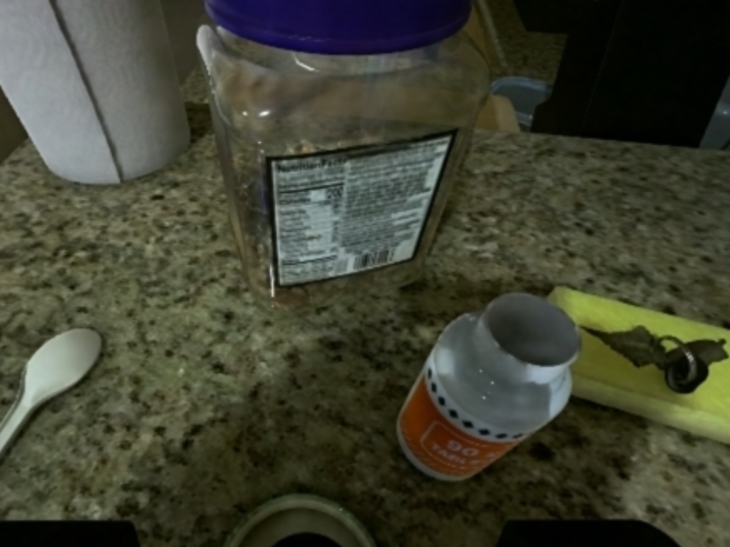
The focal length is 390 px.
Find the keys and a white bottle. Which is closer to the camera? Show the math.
Keys: pixel (680, 364), depth ≈ 21.5 cm
White bottle: pixel (517, 376), depth ≈ 12.8 cm
Comparison: 12.8 < 21.5
Answer: white bottle
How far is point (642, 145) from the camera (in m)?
0.389
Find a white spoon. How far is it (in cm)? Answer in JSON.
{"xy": [49, 367], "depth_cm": 22.0}
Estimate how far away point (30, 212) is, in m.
0.316
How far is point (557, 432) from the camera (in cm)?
21.8
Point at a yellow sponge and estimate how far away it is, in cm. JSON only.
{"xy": [722, 404], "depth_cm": 20.8}
